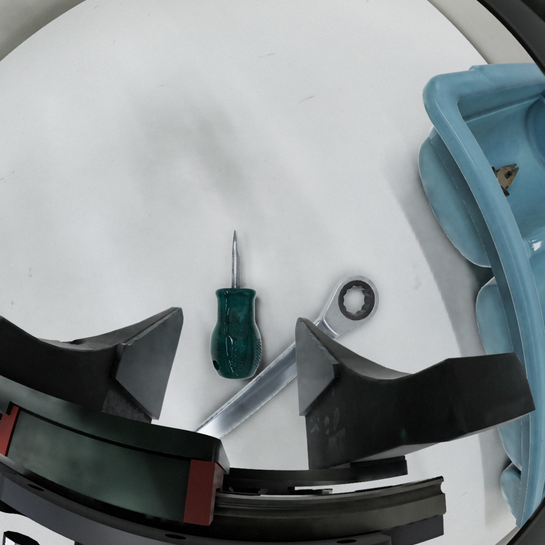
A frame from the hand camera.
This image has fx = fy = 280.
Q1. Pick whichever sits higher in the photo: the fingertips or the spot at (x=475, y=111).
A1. The spot at (x=475, y=111) is higher in the photo.

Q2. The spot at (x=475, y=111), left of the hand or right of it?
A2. Pretty sure it's right.

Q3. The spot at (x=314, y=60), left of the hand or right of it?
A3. Pretty sure it's right.

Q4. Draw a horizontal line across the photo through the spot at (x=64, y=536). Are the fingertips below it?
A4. No.

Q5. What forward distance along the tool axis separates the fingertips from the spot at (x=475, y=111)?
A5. It's 12.0 cm.

